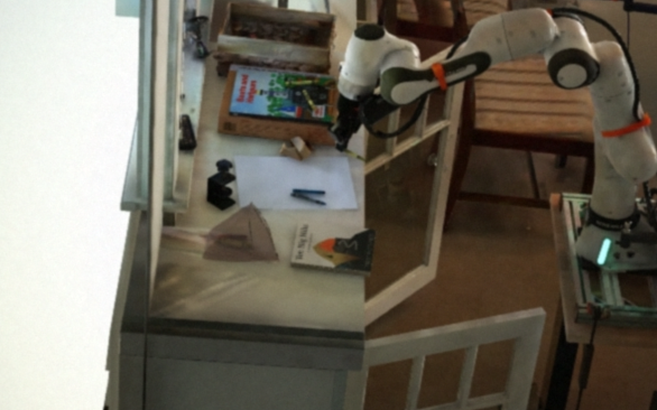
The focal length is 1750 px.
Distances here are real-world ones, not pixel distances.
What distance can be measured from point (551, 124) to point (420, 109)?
5.607 ft

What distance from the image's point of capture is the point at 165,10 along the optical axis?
357.8cm

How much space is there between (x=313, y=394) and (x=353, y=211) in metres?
0.523

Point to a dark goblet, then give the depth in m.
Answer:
(194, 35), 4.457 m

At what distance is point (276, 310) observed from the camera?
3.815 meters

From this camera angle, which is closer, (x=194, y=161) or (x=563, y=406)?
(x=194, y=161)

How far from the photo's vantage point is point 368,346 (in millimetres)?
3909

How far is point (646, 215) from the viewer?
462.6 cm

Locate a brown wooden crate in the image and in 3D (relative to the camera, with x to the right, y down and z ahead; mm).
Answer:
(268,49), at (-154, -399, 4501)

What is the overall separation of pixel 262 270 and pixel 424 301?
69.41 inches

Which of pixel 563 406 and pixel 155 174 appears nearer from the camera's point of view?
pixel 155 174

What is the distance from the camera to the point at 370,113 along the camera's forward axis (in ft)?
13.514

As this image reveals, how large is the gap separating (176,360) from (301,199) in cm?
58.4

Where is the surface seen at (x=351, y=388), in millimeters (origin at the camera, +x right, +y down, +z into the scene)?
(52, 415, 3962)

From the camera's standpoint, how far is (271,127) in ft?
14.204

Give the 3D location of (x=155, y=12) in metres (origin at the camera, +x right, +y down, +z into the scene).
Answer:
(-0.324, -0.360, 3.274)

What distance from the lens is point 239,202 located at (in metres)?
4.116

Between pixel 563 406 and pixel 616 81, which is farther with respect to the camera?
pixel 563 406

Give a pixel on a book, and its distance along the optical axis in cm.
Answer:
(316, 249), 398.0 cm

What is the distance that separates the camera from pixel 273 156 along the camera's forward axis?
429.4 centimetres
